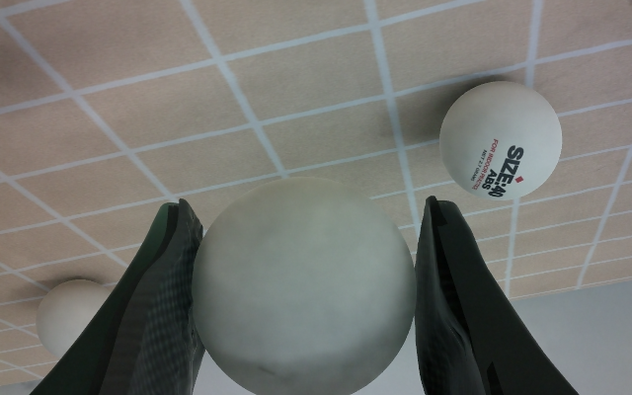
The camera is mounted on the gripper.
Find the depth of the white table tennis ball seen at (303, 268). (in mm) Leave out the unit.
110

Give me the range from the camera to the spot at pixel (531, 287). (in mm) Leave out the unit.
472

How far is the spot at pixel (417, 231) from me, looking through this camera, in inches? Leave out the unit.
14

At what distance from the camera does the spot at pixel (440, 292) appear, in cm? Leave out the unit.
11

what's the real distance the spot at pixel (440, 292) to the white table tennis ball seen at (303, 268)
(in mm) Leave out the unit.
22

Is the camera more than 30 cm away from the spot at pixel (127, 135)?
No

